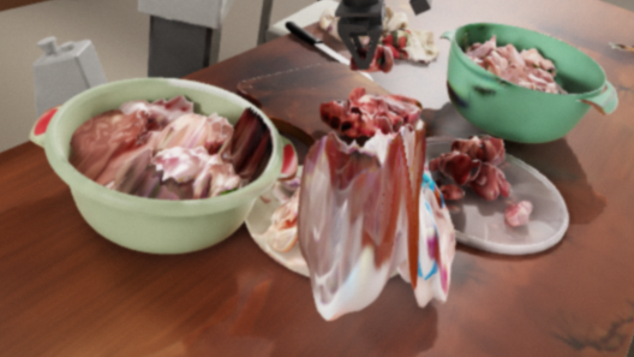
Input: How far is the spot at 465,30 beyond the raw meat located at 209,135 as seen from the camera, in metres? No need to be exact.
Output: 0.43
Input: Distance between the raw meat located at 209,135 and the green bowl located at 540,120 please
[metres] No need to be exact.
Output: 0.58
Input: Estimate how far from the lens the pale green tub located at 227,216 is. [metres] No need to be exact.
Output: 0.77
Input: At what distance from the camera does the spot at 195,100 appear, in metres? No need to be exact.
Output: 0.92
Input: How far is the green bowl located at 540,120 from where the picture was taken, in metres? No need to be exact.
Output: 1.10
